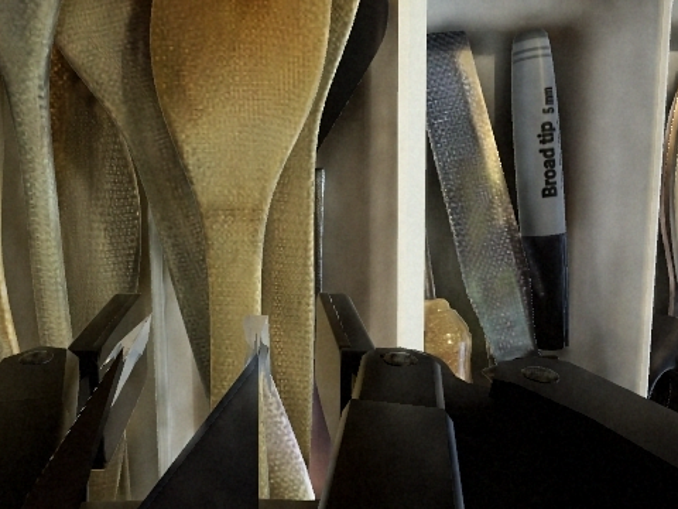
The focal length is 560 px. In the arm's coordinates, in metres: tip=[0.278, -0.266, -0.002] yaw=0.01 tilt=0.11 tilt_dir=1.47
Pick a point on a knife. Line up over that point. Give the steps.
Knife: at (464, 190)
Going straight down, the gripper lands at: (239, 288)
Gap right in the picture ≈ 0.096 m
Gap up in the picture ≈ 0.034 m
Picture right, in the arm's axes = (cos(yaw), sin(yaw)) = (cos(0.01), sin(0.01)) = (1.000, 0.010)
Picture up, in the arm's axes = (-sin(yaw), cos(yaw)) = (-0.010, 1.000)
Move = gap right × picture right + gap up × picture up = 0.096 × (1.000, 0.010) + 0.034 × (-0.010, 1.000) = (0.096, 0.035) m
Target = tip + move = (0.278, -0.266) + (0.096, 0.035) = (0.374, -0.231) m
Length of the move = √(0.096² + 0.035²) = 0.102 m
Lined up to begin with (within 0.02 m)? 0.102 ≥ 0.02, so no
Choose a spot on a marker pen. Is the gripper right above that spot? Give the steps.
Marker pen: at (531, 119)
Going straight down, the gripper lands at: (239, 288)
Gap right in the picture ≈ 0.124 m
Gap up in the picture ≈ 0.064 m
Picture right, in the arm's axes = (cos(yaw), sin(yaw)) = (cos(0.01), sin(0.01)) = (1.000, 0.010)
Picture up, in the arm's axes = (-sin(yaw), cos(yaw)) = (-0.010, 1.000)
Move = gap right × picture right + gap up × picture up = 0.124 × (1.000, 0.010) + 0.064 × (-0.010, 1.000) = (0.123, 0.065) m
Target = tip + move = (0.278, -0.266) + (0.123, 0.065) = (0.401, -0.201) m
Length of the move = √(0.123² + 0.065²) = 0.139 m
Lined up (within 0.02 m)? 0.139 ≥ 0.02, so no
